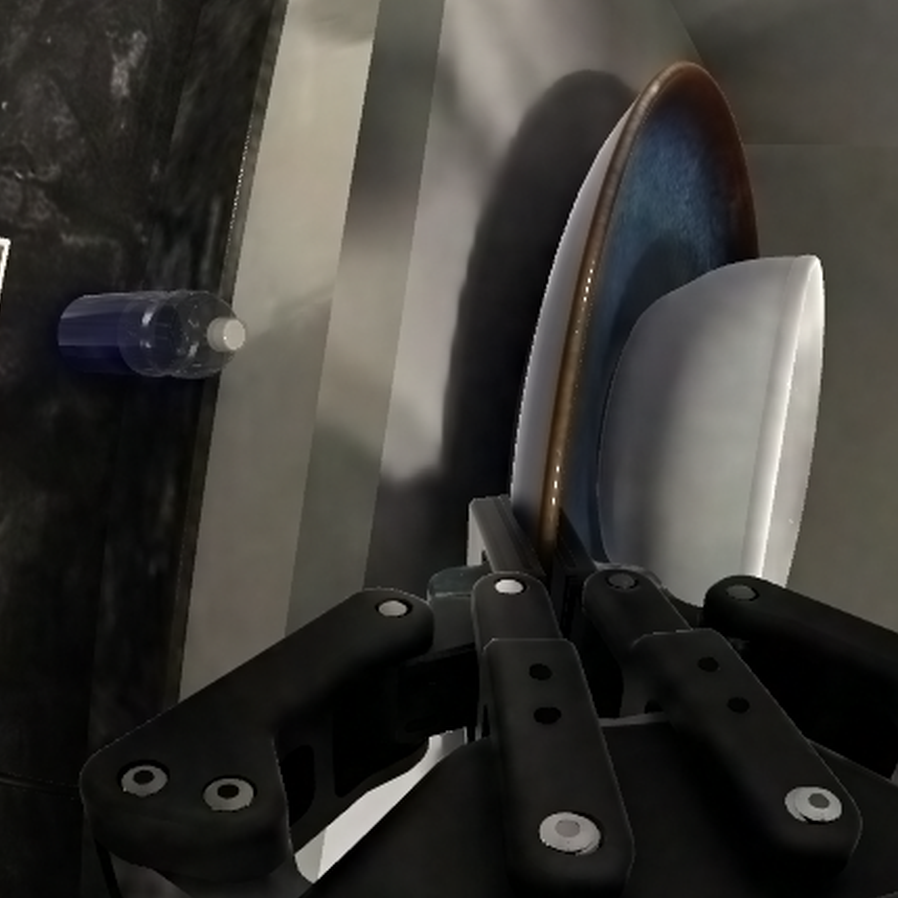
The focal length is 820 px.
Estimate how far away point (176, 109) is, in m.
0.68
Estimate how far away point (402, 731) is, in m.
0.12
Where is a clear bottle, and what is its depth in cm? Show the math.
Pixel: (84, 342)
Edges: (143, 374), (148, 291)
Size in the image = √((148 − 143)² + (374 − 291)²) = 83 px
True size ≈ 5.9 cm
Distance from the camera = focal length × true size / size in the image = 820 × 5.9 / 83 = 58.3 cm
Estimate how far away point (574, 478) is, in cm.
20.4
